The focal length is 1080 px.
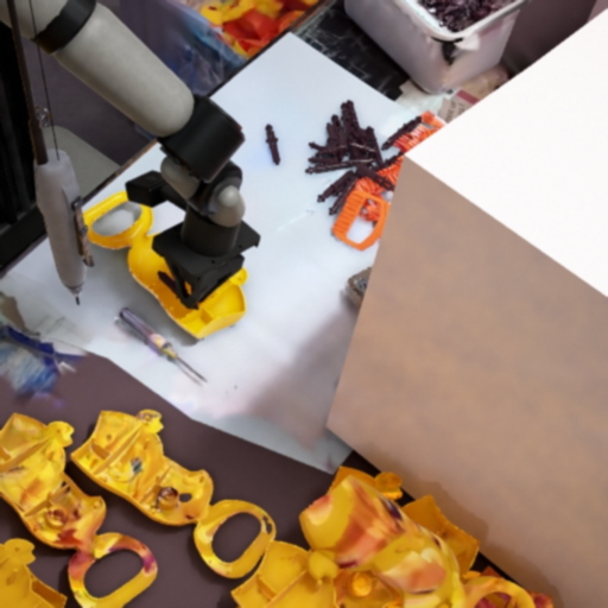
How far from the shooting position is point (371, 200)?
1301 millimetres

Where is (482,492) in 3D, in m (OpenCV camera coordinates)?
(0.165, 0.174, 0.997)

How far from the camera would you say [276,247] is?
4.189ft

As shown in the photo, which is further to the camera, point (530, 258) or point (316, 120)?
point (316, 120)

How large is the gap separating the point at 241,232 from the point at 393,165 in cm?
28.6

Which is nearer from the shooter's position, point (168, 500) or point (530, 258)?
point (530, 258)

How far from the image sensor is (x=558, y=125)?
0.788m

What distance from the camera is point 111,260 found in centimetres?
125.0

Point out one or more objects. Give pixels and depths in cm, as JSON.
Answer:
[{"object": "grey tapered cylinder", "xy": [52, 196], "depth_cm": 95.1}, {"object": "white plastic tub", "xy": [442, 57], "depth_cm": 136.5}, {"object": "yellow shell", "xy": [114, 464], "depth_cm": 111.0}]

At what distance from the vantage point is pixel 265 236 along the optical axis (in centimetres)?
128.4

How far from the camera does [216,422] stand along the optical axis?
114.8 centimetres

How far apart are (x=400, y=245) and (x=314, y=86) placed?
63.8 centimetres

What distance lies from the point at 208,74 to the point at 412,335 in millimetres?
1208

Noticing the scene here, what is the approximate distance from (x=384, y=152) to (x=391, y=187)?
0.088 metres

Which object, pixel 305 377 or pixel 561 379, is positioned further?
pixel 305 377

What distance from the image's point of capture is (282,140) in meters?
1.367

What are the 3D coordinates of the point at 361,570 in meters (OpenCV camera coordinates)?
(0.051, 0.238, 0.966)

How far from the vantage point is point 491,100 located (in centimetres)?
79.6
